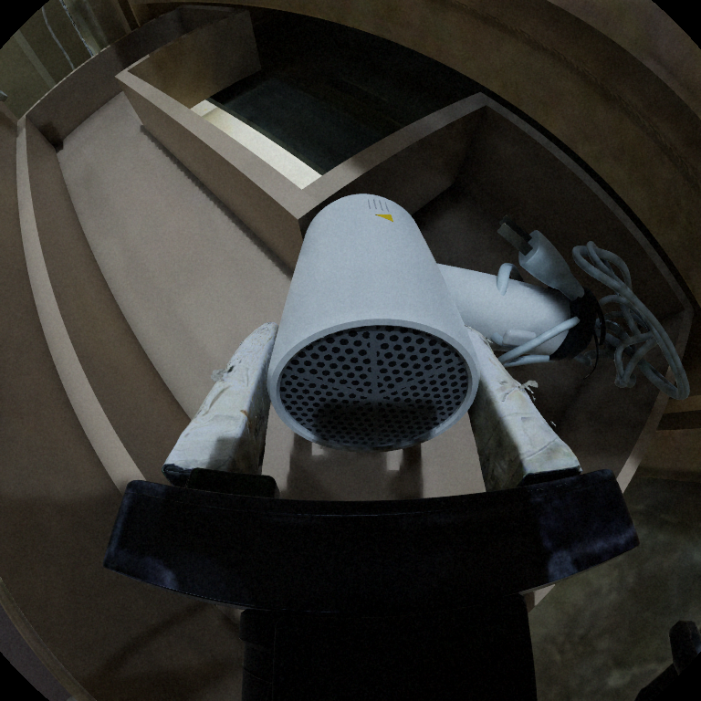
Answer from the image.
lens-to-white hair dryer located at (375, 278) distance (millimeters)	90
the white hair dryer located at (375, 278) → the spot at (298, 377) length (millimeters)	37
lens-to-spot at (147, 89) distance (millimeters)	219
the spot at (254, 625) observed depth (millimeters)	36
range to the spot at (459, 300) (millimeters)	133
depth to the spot at (298, 377) (millimeters)	96
measured depth of the spot at (300, 350) (millimeters)	86
